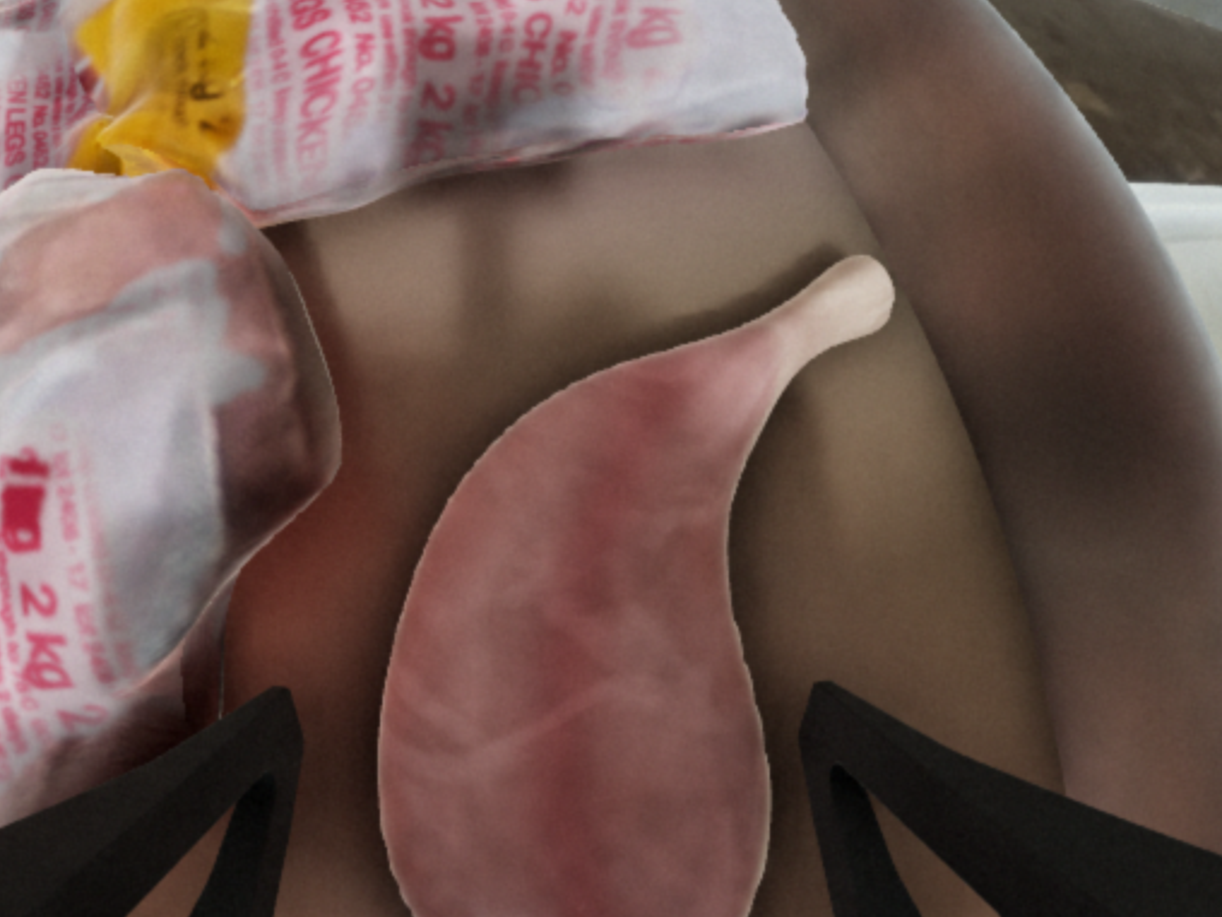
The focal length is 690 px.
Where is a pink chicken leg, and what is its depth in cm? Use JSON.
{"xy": [537, 756], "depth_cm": 10.5}
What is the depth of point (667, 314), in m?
0.157
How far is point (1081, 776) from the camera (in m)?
0.114
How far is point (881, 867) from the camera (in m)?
0.083
